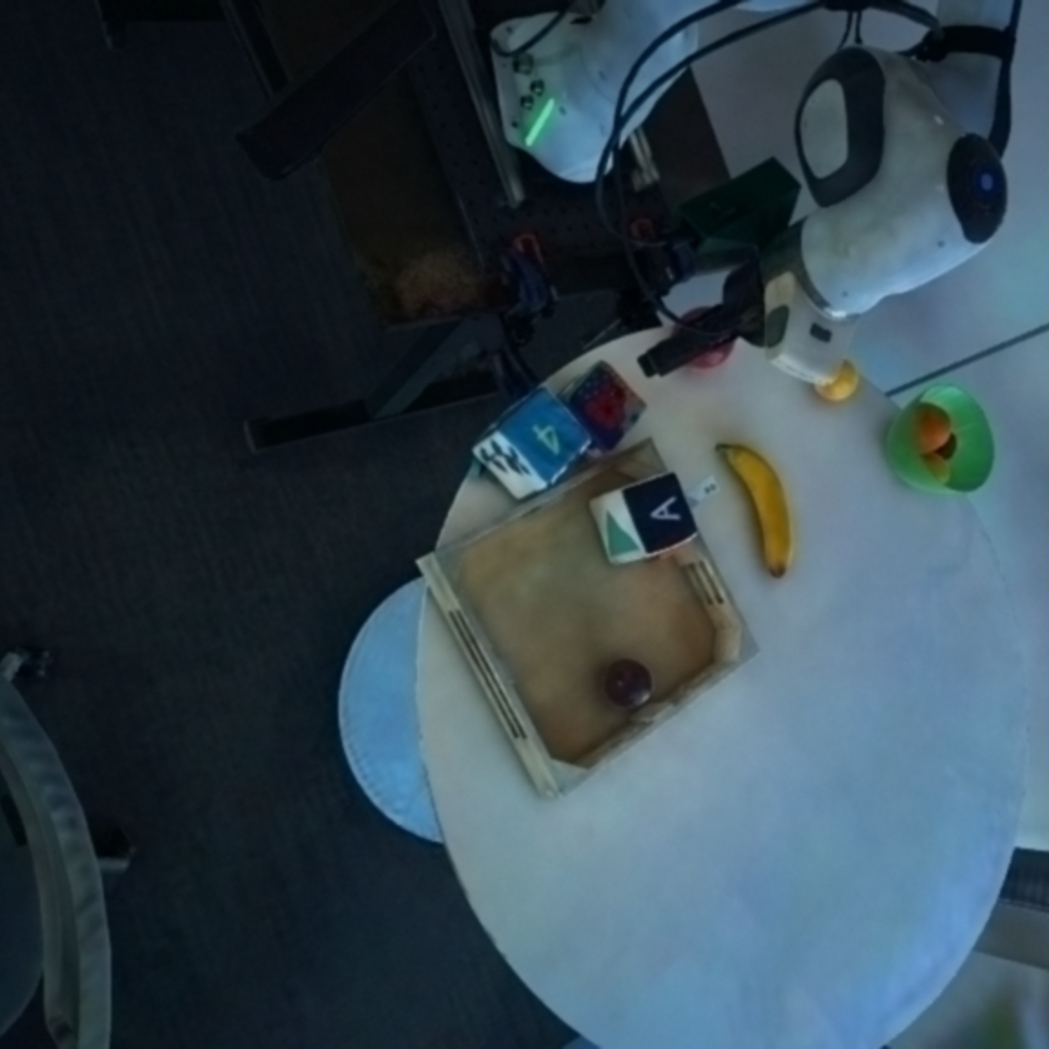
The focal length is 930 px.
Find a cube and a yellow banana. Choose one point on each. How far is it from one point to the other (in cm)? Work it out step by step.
Cube: at (525, 452), depth ~ 95.9 cm
Yellow banana: at (753, 461), depth ~ 115.8 cm
Difference across the image ~ 26.9 cm
Depth difference = 115.8 - 95.9 = 19.9 cm
Distance = sqrt(difference across the image**2 + depth difference**2) = sqrt(26.9**2 + 19.9**2) = 33.5 cm
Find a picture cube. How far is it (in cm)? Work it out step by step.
Pixel: (600, 417)
Opposite edges: (565, 386), (619, 443)
Span in pixels = sqrt((619 - 565)**2 + (443 - 386)**2) = 79 px
Actual span ~ 8.5 cm
Depth = focal length * actual span / span in pixels = 930 * 8.5 / 79 = 100.1 cm
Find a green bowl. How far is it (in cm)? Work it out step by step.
Pixel: (906, 450)
Opposite edges: (940, 384), (940, 493)
Span in pixels = 493 - 384 = 109 px
Actual span ~ 15.5 cm
Depth = focal length * actual span / span in pixels = 930 * 15.5 / 109 = 132.2 cm
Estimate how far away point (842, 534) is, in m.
1.251
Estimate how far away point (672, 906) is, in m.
1.031
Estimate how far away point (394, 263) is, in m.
1.094
